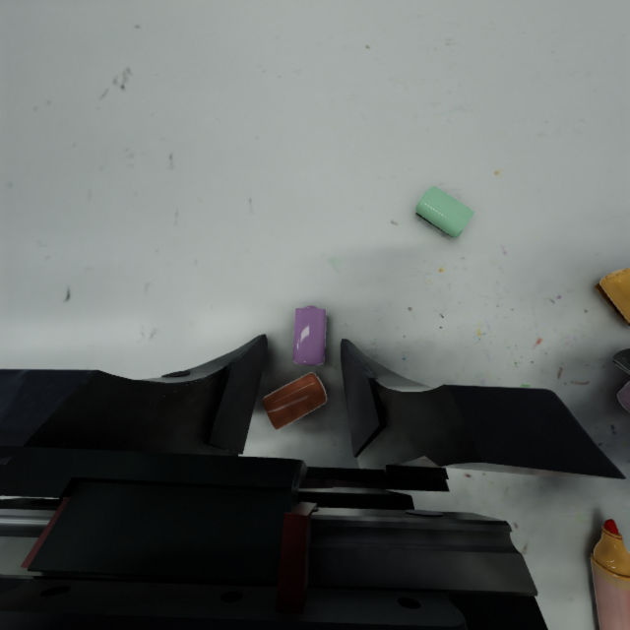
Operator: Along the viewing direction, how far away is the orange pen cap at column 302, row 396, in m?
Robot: 0.131
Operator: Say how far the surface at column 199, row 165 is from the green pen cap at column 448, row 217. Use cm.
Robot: 22.1
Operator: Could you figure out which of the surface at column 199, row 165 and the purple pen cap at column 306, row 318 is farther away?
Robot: surface at column 199, row 165
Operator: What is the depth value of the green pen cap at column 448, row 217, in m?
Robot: 0.153
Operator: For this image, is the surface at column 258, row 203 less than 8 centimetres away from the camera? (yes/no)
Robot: no
